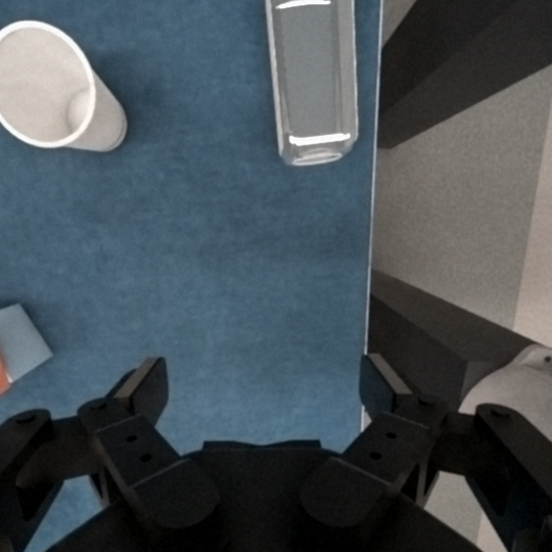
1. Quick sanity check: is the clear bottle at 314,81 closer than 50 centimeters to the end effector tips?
yep
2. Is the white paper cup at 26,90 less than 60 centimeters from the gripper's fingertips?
yep
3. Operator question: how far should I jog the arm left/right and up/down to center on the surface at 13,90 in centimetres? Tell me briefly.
Move the gripper 18.5 centimeters left and 15.9 centimeters up.
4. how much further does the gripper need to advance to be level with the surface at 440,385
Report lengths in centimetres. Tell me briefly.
Approximately 25.8 centimeters.
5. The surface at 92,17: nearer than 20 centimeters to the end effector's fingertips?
nope
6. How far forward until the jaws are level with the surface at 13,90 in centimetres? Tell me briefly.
14.0 centimeters from the fingertips.
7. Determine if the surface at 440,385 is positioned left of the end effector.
nope
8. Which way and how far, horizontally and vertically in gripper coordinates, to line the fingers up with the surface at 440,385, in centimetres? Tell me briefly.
Move 22.9 centimeters right and 14.3 centimeters down.
